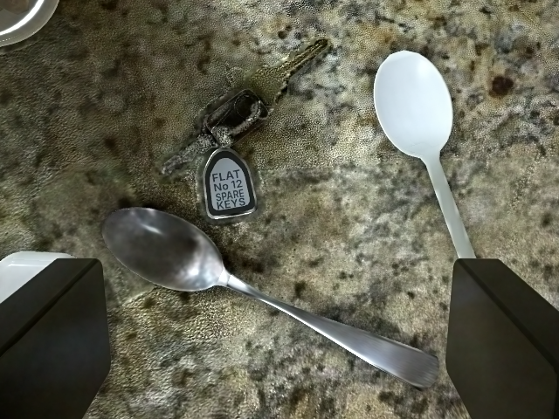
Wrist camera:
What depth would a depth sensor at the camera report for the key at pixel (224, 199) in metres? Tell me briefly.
The key at pixel (224, 199) sits about 0.257 metres away.
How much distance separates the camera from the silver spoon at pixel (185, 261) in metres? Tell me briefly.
It's about 0.257 metres away.
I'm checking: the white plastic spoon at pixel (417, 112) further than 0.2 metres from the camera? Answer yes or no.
Yes.
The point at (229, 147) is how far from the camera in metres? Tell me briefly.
Close to 0.259 metres.
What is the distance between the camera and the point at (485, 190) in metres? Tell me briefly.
That's 0.260 metres.
